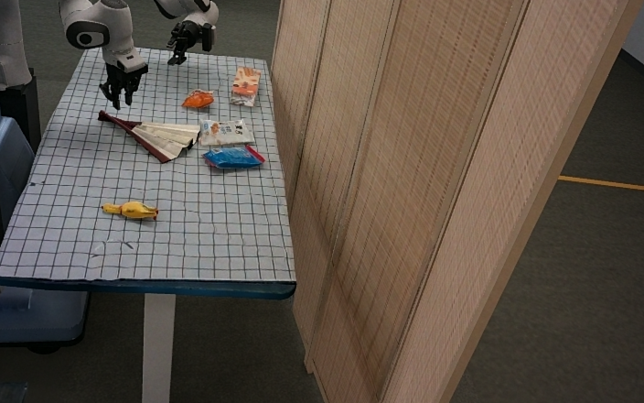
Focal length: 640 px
how far away is the white snack bag at (234, 134) from the yellow rubber chicken at (134, 207)
Reply in plain English.
The 3D distance between the yellow rubber chicken at (134, 207) and the white snack bag at (234, 134) comes to 1.7 ft.

Work out how far the folding paper fan at (171, 140) is from the orange snack box at (240, 90). Reply in plain English.
The actual distance between the folding paper fan at (171, 140) and the orange snack box at (240, 90) is close to 1.3 ft.

Is the white snack bag at (234, 134) less than 10 ft out from the lens?
yep

Estimate how far from the lens the yellow rubber chicken at (134, 207) is. Reply in plain English.
As far as I can tell, the yellow rubber chicken at (134, 207) is 5.5 ft from the camera.

depth from camera for the orange snack box at (240, 90)
Reply in plain English.
The orange snack box at (240, 90) has a depth from the camera of 7.5 ft.

Is it the surface at (48, 244) or the surface at (364, 109) that's farther from the camera? Reply in plain English.
Of the surface at (48, 244) and the surface at (364, 109), the one farther from the camera is the surface at (364, 109).

How far off is the folding paper fan at (171, 140) from whoever took this picture? Reply in plain English.
The folding paper fan at (171, 140) lies at roughly 6.5 ft from the camera.

